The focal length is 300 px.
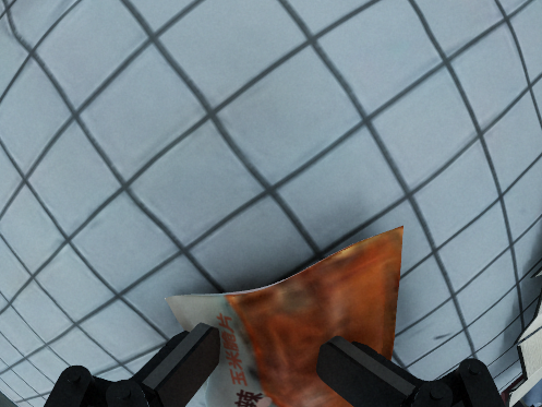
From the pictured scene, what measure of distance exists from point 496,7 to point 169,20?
0.479 feet

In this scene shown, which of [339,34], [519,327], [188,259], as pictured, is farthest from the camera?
[519,327]

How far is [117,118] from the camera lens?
10.3 centimetres

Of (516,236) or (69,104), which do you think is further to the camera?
(516,236)

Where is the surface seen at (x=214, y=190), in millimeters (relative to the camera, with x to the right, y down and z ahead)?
(-22, -5, 115)

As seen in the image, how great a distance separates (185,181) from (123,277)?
61 mm

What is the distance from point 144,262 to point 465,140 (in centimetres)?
15.6

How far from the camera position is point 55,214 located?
0.383 feet

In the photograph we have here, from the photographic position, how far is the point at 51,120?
101mm

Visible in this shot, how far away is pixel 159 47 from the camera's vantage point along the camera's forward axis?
0.096m

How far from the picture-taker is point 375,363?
87 millimetres

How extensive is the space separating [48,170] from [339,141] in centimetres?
12.8

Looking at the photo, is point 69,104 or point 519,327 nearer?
point 69,104

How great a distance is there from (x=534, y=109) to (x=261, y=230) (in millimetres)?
156

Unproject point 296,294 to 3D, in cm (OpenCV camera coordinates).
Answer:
(0.9, 3.2, 10.2)

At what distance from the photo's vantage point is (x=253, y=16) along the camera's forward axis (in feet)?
0.308

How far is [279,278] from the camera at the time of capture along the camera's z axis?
0.132m

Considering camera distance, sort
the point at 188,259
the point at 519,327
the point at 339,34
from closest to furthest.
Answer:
the point at 339,34 < the point at 188,259 < the point at 519,327

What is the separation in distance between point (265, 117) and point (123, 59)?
0.061 metres

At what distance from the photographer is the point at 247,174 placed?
113 millimetres

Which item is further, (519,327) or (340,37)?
(519,327)

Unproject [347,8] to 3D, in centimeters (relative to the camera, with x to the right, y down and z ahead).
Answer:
(3.0, -7.3, 9.4)

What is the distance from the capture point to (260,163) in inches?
4.40
